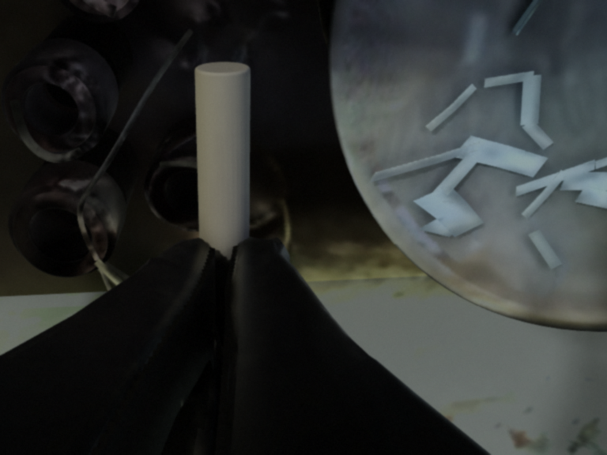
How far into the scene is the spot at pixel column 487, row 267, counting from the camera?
Around 344 millimetres.

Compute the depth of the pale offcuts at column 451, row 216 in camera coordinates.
Around 330 millimetres.

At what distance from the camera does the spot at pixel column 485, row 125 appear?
Around 331 millimetres.

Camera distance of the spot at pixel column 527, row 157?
Around 338 millimetres.

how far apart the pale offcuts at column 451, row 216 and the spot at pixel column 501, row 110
Around 53 millimetres.

